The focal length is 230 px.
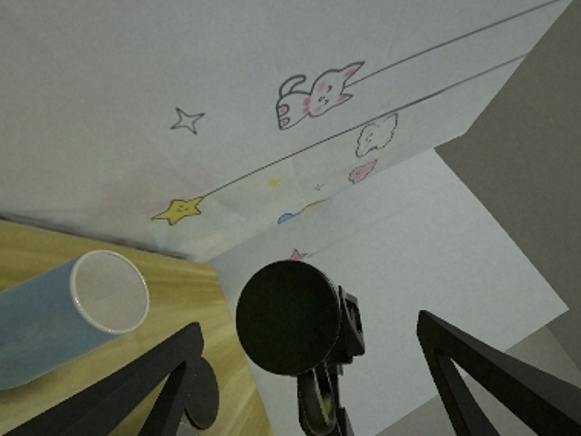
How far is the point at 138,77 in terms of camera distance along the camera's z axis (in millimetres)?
210

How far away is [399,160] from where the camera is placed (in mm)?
650

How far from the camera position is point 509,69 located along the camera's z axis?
0.46 m

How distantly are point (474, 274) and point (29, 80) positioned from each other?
0.94m

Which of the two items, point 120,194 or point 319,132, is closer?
point 120,194

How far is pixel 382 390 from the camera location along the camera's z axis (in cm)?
60.0

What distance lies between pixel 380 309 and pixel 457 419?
661 millimetres

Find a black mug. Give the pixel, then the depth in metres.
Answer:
[302,312], 0.170 metres

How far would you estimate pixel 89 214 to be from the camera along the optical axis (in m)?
0.33

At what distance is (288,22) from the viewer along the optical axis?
8.40 inches

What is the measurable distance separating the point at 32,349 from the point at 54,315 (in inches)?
1.16

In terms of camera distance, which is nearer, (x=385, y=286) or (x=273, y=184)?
(x=273, y=184)

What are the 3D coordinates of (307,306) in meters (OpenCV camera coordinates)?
(0.016, 0.066, 0.170)

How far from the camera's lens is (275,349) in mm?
167

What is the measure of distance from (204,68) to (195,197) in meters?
0.25

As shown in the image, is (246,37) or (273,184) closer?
(246,37)

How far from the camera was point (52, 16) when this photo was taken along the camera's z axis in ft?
0.53

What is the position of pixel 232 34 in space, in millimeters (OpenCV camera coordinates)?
(-48, -162, 206)

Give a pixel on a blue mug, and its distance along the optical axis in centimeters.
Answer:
(0, 343), 18.9 centimeters
